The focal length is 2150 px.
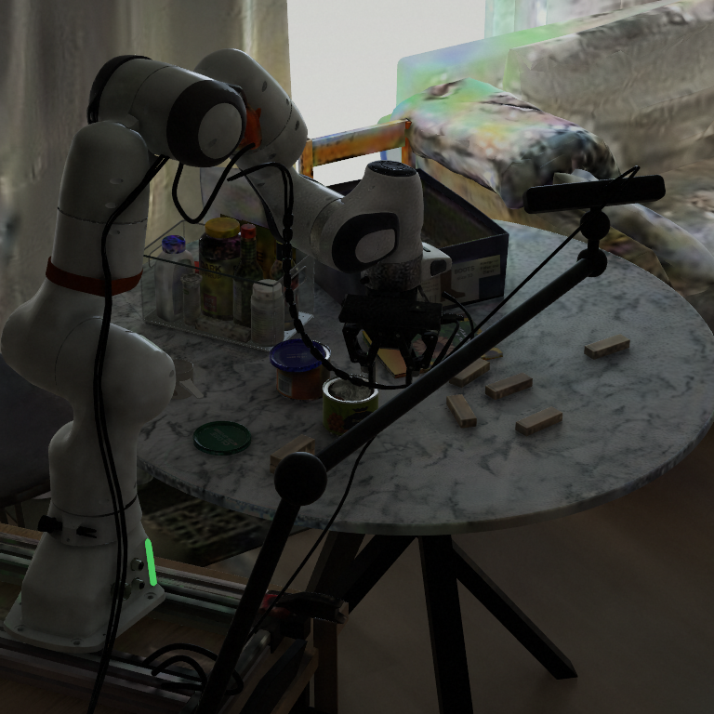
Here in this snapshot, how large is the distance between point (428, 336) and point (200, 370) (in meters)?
0.485

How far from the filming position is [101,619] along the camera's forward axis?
2733 millimetres

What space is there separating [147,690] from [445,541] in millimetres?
1036

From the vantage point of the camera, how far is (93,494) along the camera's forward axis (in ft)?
8.887

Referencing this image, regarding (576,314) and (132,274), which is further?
(576,314)

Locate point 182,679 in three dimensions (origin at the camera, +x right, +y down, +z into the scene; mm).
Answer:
(-218, 403, 2693)

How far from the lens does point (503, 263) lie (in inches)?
141.80

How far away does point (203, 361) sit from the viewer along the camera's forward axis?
11.228ft

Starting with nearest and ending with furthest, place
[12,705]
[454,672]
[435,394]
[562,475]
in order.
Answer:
[12,705] → [562,475] → [435,394] → [454,672]

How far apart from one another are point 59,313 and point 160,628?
469 mm

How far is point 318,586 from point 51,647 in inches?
49.86

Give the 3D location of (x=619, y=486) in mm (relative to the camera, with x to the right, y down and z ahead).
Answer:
(379, 187, 3113)

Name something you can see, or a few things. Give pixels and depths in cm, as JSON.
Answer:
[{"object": "wooden block", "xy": [459, 412], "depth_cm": 326.2}, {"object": "green lid", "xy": [236, 439], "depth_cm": 320.5}]

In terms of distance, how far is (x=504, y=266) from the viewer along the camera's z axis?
360.5cm

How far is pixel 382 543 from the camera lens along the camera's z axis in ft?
11.683

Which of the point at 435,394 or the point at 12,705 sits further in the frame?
the point at 435,394

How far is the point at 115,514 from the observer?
268.2 cm

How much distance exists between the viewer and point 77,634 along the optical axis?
2.712 m
